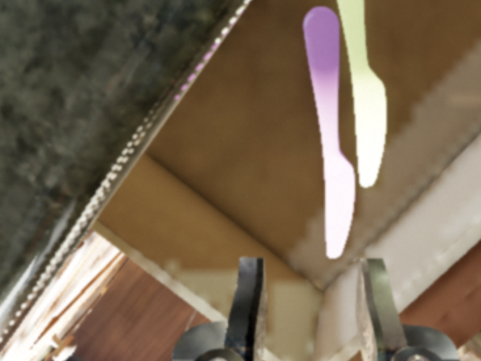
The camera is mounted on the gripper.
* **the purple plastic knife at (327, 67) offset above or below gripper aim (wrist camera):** 0.025 m up
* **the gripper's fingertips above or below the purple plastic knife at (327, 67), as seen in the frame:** below
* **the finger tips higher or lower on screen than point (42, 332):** higher
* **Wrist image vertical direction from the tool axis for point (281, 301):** down
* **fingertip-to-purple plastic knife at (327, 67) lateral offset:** 0.014 m right
